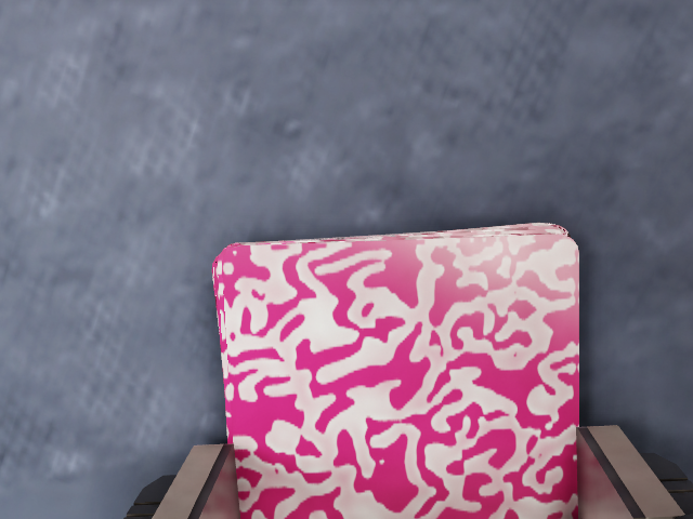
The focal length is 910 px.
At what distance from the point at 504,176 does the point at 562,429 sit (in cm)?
4.3

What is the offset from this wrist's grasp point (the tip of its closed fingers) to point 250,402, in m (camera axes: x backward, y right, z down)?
(0.002, -0.026, -0.016)

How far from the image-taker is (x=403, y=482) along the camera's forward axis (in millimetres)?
151

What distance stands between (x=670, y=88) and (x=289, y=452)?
86 mm

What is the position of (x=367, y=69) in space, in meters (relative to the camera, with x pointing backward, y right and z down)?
(-0.146, 0.003, -0.031)

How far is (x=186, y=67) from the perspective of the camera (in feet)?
0.48

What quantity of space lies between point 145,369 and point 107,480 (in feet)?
0.07

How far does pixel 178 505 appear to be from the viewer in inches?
5.00

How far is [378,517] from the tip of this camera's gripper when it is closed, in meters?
0.006

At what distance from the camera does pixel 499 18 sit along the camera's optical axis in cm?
14.4

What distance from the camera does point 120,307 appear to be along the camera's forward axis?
0.15 meters

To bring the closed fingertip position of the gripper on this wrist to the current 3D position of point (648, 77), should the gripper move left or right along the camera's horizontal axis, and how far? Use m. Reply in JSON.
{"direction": "right", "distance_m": 0.038}

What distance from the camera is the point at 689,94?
0.14m

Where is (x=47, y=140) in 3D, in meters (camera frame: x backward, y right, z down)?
(-0.149, -0.049, -0.020)

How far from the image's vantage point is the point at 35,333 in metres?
0.15

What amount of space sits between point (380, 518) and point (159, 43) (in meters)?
0.09

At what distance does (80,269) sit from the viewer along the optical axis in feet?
0.50

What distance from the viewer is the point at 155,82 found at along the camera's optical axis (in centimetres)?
14.7

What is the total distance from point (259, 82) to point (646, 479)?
8.4cm

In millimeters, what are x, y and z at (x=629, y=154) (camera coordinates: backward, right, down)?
(-146, 46, -17)
